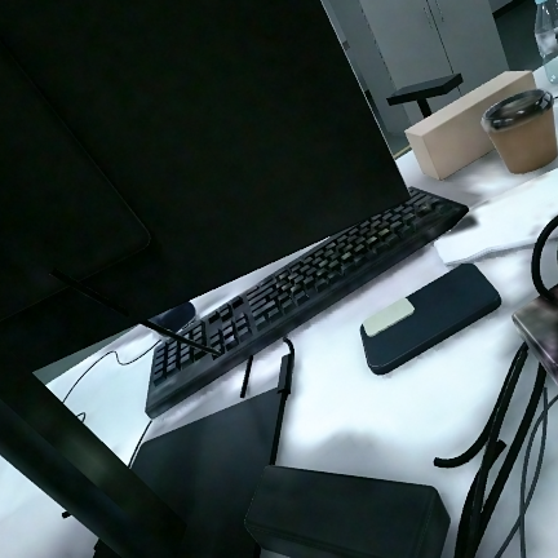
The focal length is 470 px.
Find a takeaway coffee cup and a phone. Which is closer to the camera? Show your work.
Takeaway coffee cup: pixel (531, 132), depth ≈ 52.8 cm
Phone: pixel (472, 295), depth ≈ 40.5 cm
Depths: 40.5 < 52.8
Answer: phone
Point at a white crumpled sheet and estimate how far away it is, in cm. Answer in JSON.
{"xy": [486, 222], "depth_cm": 49.3}
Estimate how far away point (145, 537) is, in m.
0.314
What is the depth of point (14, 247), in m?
0.297
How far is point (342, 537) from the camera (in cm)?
25.6
